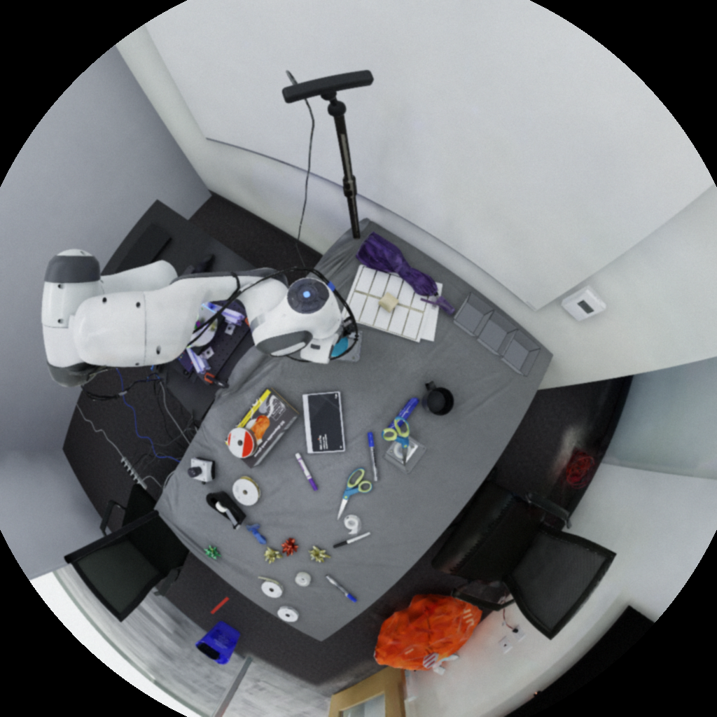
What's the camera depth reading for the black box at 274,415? 819 millimetres
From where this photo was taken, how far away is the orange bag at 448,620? 1025 millimetres
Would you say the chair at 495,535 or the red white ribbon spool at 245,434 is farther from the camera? The chair
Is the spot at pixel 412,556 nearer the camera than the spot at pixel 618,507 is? Yep
